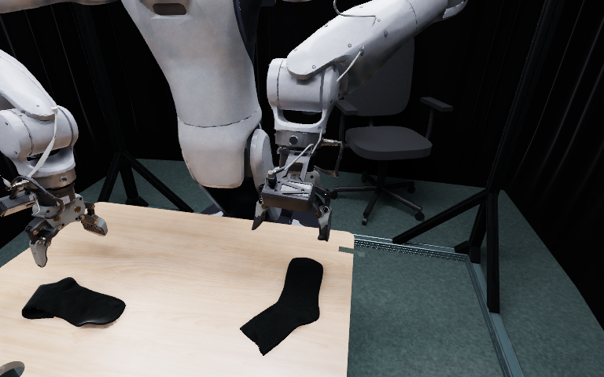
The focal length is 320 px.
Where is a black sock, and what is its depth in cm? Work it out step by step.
Position in the image: (60, 293)
Endpoints: (32, 295), (124, 310)
Size in the image = sqrt((124 - 32)**2 + (310 - 295)**2) = 93 px
Physical size ~ 18.5 cm
Distance from the camera = focal length * physical size / size in the image = 320 * 18.5 / 93 = 63.7 cm
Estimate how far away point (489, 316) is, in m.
1.36
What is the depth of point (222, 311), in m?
0.65
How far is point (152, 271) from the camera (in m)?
0.74
